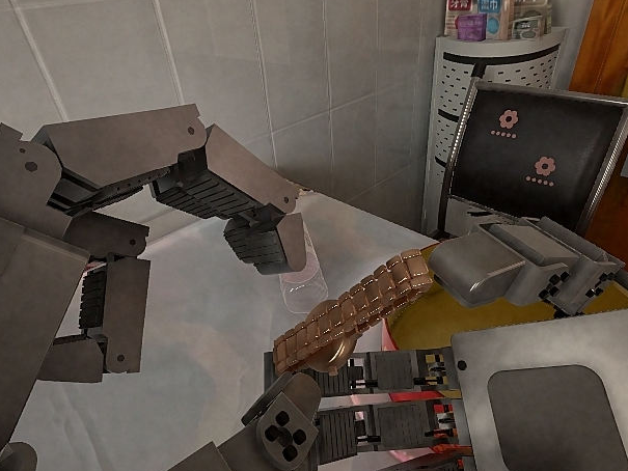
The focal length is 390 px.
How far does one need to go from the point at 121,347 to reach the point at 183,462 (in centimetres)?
10.0

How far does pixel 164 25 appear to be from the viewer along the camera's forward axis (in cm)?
68.6

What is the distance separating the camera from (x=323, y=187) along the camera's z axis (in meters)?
1.143

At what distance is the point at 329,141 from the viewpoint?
1091mm

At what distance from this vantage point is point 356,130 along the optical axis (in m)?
1.154

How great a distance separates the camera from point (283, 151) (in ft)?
3.237

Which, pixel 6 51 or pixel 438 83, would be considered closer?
pixel 6 51

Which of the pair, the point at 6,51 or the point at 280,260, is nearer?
the point at 280,260

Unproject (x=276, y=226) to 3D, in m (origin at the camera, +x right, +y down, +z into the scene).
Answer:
(-0.017, -0.004, 0.172)

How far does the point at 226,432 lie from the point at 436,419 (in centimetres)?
25.8

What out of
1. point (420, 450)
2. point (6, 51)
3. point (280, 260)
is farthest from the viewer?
point (6, 51)

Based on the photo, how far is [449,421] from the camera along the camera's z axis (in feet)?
0.755

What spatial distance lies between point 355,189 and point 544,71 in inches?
26.52

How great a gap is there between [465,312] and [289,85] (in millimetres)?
666

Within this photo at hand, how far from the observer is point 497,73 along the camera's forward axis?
1.136m

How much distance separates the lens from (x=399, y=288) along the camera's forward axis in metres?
0.141

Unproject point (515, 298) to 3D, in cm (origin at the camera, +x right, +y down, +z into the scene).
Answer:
(7.3, 2.3, 14.2)

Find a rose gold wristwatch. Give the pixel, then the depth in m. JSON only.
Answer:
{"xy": [342, 329], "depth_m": 0.157}
